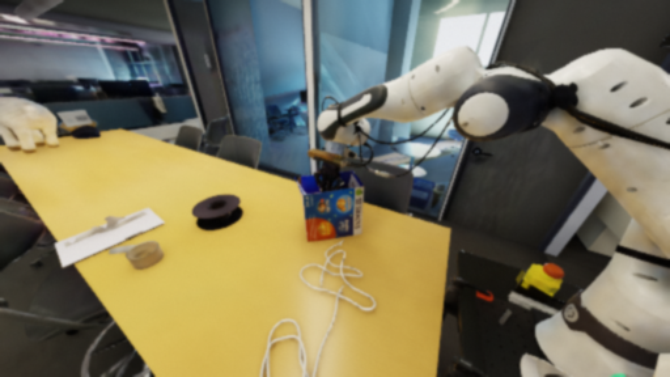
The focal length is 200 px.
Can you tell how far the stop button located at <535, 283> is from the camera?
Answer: About 21.3 in from the camera.
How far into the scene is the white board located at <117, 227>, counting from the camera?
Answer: I'd estimate 34.4 in.
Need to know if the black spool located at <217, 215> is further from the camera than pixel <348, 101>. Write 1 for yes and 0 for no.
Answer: 1
